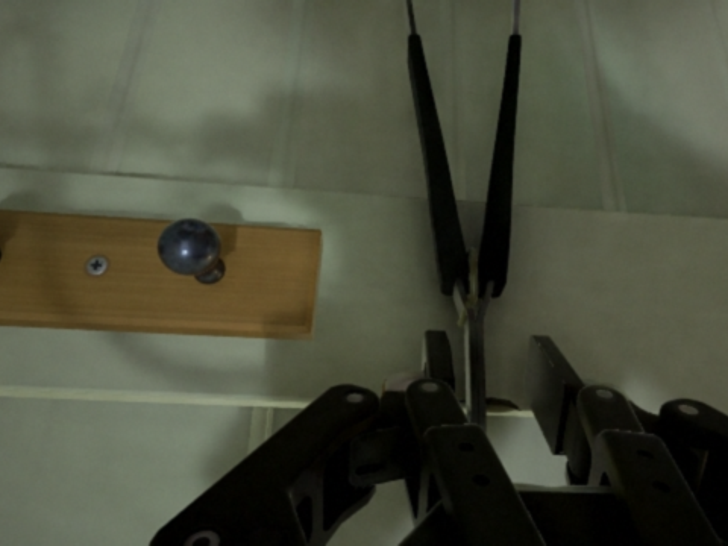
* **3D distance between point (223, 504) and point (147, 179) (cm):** 17.1
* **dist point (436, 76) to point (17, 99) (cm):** 21.3
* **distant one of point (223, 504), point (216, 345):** point (216, 345)
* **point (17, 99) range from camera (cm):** 26.2
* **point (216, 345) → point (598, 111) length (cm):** 23.2
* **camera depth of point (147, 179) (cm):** 22.0
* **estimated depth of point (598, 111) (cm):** 26.5
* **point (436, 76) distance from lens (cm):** 27.2
